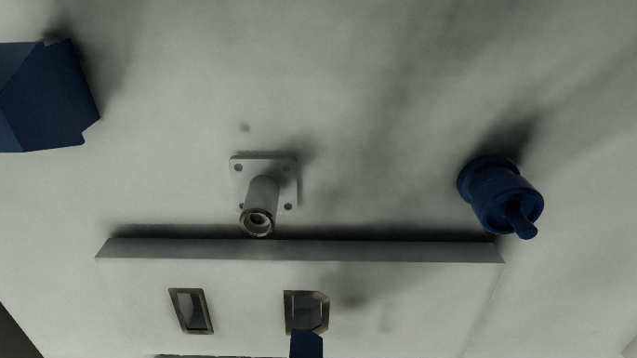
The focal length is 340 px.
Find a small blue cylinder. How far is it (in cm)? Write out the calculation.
Location: (496, 209)
Edge pixels: (470, 161), (534, 237)
Span in pixels = √((534 - 470)² + (237 - 161)²) = 99 px
Actual span ≈ 2.3 cm
Distance from the camera = focal length × actual span / span in pixels = 340 × 2.3 / 99 = 7.9 cm
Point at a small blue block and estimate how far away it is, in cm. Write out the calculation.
Location: (27, 96)
Edge pixels: (16, 41), (24, 152)
Span in pixels = √((24 - 16)² + (152 - 41)²) = 111 px
Actual span ≈ 2.1 cm
Distance from the camera = focal length × actual span / span in pixels = 340 × 2.1 / 111 = 6.4 cm
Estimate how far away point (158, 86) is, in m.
0.079
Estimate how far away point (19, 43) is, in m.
0.063
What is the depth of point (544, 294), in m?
0.114
